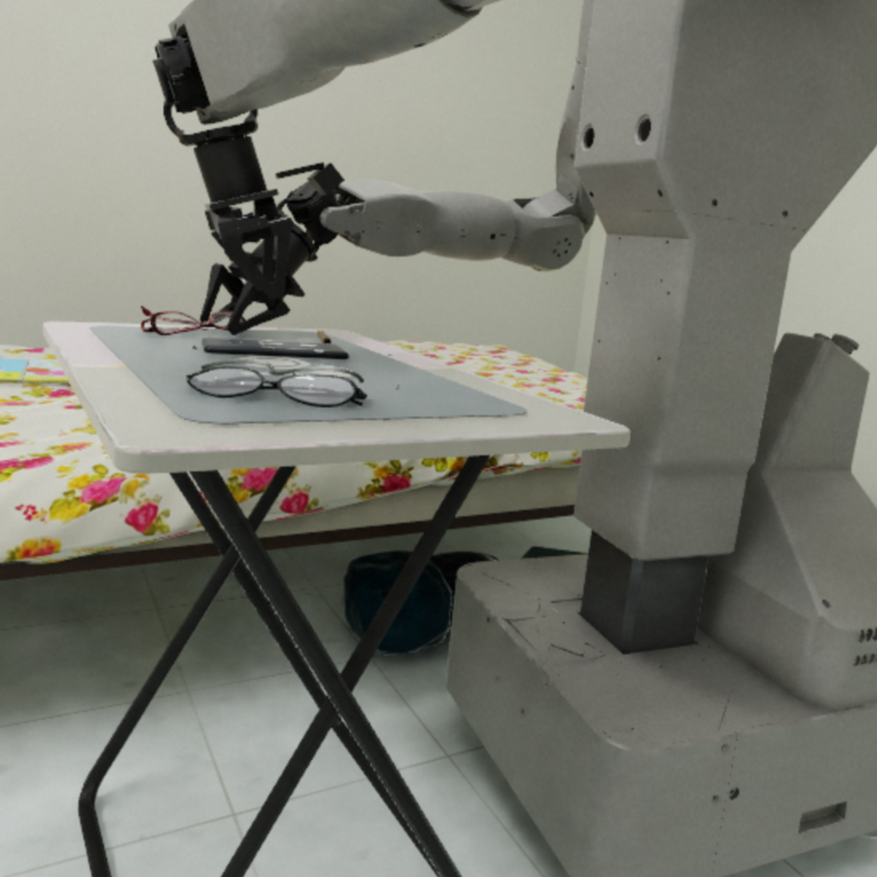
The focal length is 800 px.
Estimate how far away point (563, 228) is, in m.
1.329
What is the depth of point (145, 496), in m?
1.096
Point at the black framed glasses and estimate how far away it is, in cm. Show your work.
Location: (214, 385)
Opposite edges: (190, 375), (360, 389)
Size in pixels = √((360 - 190)² + (389 - 375)²) = 171 px
Actual size ≈ 13.9 cm
Distance = focal length × actual size / size in pixels = 800 × 13.9 / 171 = 65.0 cm
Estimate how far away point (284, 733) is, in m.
1.190
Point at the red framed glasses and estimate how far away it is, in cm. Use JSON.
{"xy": [220, 318], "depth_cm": 99.8}
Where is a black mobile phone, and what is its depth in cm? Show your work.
Location: (207, 342)
Opposite edges: (202, 345), (346, 352)
Size in pixels = √((346 - 202)² + (352 - 345)²) = 144 px
Actual size ≈ 15.1 cm
Distance = focal length × actual size / size in pixels = 800 × 15.1 / 144 = 83.9 cm
